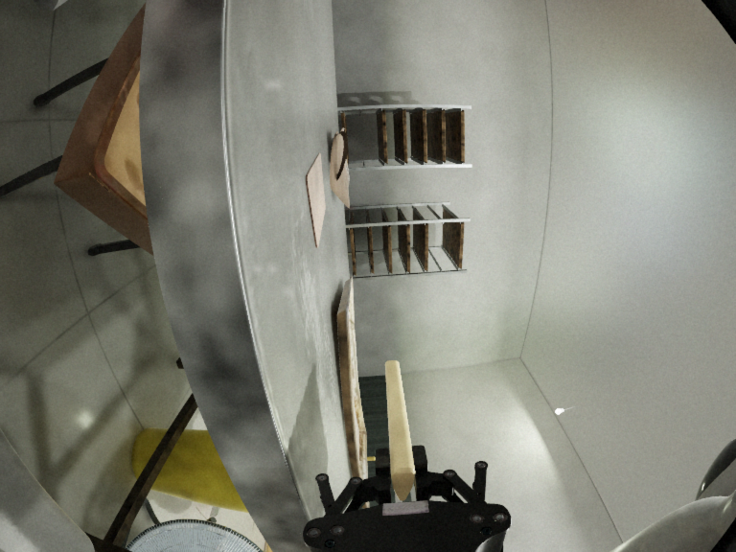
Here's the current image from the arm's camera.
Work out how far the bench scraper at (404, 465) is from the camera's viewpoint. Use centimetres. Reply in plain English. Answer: Roughly 15.4 centimetres.
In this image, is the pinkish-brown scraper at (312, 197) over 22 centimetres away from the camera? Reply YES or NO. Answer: YES
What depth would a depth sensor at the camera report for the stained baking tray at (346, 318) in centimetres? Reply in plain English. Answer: Looks like 47.0 centimetres.
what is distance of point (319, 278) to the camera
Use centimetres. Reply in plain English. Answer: That's 37.9 centimetres.
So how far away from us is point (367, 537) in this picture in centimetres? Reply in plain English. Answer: I'd estimate 10.5 centimetres.
